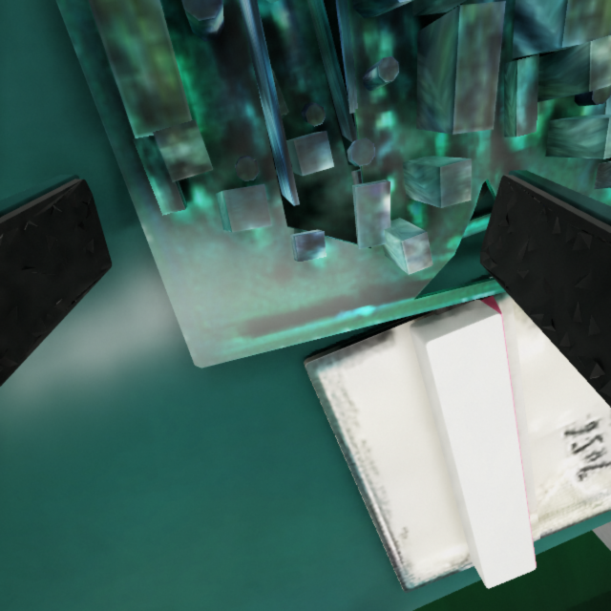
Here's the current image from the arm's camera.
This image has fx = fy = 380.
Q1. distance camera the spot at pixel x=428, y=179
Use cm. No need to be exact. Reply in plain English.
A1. Measured from the camera, the spot at pixel x=428, y=179 is 9 centimetres away.

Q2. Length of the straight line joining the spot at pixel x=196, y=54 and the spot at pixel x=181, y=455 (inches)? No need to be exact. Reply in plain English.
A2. The distance from the spot at pixel x=196, y=54 to the spot at pixel x=181, y=455 is 5 inches.

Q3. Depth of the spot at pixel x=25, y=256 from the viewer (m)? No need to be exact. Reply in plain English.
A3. The spot at pixel x=25, y=256 sits 0.07 metres from the camera.

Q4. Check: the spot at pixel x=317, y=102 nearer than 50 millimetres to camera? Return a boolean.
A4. false

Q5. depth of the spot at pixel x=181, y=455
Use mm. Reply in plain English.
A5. The spot at pixel x=181, y=455 is at a depth of 147 millimetres.

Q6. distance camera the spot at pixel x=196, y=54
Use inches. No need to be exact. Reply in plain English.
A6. The spot at pixel x=196, y=54 is at a depth of 3 inches.

